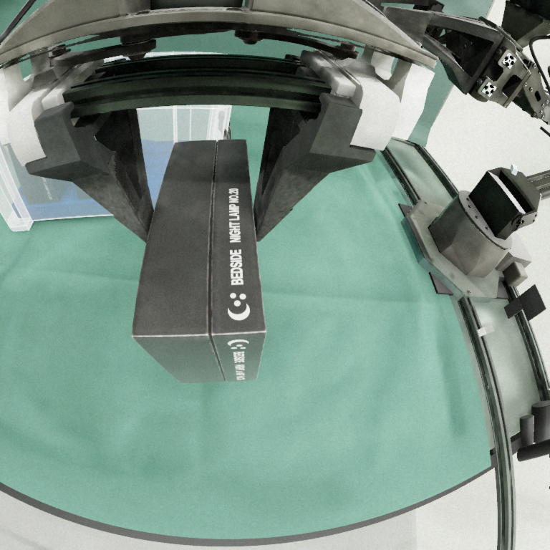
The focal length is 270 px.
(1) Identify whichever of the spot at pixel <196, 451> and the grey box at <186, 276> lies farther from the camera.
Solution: The spot at pixel <196, 451> is the farther one.
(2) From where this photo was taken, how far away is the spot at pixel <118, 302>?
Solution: About 23.2 cm from the camera.
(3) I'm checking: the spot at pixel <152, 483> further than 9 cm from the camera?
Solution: Yes.
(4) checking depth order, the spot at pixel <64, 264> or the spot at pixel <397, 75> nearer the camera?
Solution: Going with the spot at pixel <397, 75>.
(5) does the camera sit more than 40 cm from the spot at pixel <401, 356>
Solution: No.
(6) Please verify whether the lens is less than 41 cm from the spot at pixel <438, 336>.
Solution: Yes.
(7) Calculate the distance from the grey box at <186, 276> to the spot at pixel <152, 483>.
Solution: It comes to 17.8 cm.
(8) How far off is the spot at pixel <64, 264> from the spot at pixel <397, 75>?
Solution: Best guess: 32.8 cm.
